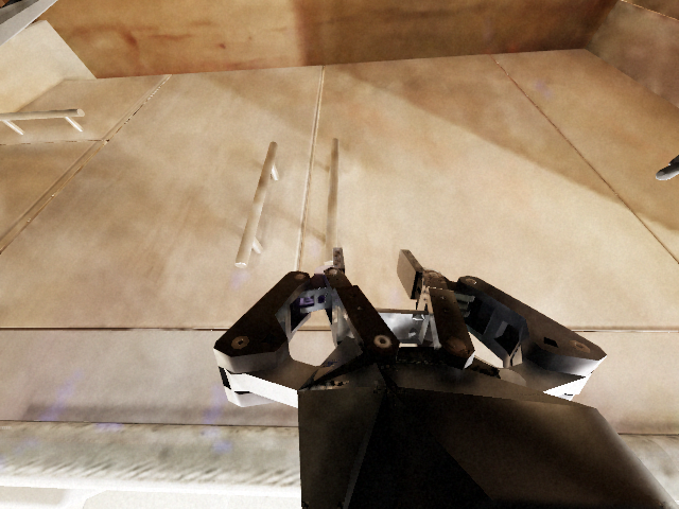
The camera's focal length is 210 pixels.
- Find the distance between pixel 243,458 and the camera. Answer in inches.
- 5.8 inches
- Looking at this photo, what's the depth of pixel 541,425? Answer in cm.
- 3.7 centimeters
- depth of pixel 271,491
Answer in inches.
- 5.5 inches
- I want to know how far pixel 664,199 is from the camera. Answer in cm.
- 26.4 centimeters
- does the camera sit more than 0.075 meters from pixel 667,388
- yes
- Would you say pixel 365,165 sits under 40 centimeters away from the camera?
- yes
